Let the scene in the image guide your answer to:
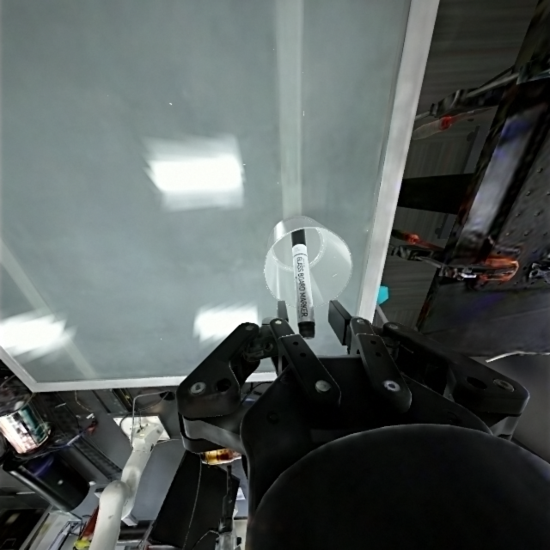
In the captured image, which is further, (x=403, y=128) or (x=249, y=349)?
(x=403, y=128)

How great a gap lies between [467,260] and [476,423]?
31.7 cm

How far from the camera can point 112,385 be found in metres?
0.368

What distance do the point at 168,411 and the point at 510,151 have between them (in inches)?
70.79

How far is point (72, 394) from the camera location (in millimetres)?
1174

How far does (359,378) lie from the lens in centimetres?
8.0

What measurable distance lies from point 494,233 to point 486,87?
17.2 cm

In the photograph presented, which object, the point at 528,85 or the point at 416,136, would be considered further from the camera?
the point at 416,136

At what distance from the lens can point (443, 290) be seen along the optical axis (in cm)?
29.8

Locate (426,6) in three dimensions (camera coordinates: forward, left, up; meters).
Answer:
(0.160, -0.131, 0.232)

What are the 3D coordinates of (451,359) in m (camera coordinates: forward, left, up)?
(0.087, -0.083, -0.040)

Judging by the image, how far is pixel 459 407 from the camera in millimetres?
67

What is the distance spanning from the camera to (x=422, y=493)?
0.089 feet

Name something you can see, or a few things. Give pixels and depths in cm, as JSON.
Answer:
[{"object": "marker", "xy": [300, 264], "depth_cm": 19.1}]

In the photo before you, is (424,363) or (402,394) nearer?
(402,394)

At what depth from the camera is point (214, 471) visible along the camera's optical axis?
1416 millimetres

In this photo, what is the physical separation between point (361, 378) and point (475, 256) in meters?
0.332

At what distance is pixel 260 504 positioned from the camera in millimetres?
40
